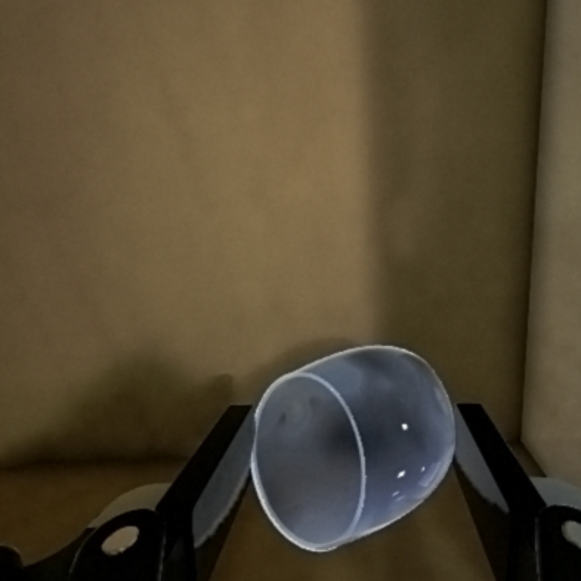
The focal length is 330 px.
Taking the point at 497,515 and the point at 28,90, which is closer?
the point at 497,515

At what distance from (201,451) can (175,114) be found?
0.119 meters

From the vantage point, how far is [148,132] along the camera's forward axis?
0.140 meters

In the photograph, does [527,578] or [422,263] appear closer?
[527,578]

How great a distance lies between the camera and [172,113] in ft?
0.446

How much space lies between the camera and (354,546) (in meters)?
0.112

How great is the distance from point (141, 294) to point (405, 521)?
0.453 ft

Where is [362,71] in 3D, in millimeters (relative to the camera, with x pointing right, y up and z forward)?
(30, 83, 116)

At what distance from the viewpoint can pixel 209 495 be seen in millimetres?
74

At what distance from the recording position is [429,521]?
11.3cm

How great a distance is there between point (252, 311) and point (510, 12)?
154mm

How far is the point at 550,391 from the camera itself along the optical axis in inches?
4.32

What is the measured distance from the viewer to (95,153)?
0.481ft

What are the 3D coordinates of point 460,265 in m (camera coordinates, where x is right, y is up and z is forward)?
(0.075, 0.011, 0.124)

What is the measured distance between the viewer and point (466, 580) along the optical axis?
0.303ft

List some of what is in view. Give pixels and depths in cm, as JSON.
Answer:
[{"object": "translucent cup", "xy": [333, 447], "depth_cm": 8.2}]

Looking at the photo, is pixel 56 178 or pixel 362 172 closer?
pixel 362 172

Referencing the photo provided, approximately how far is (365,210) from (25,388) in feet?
0.562
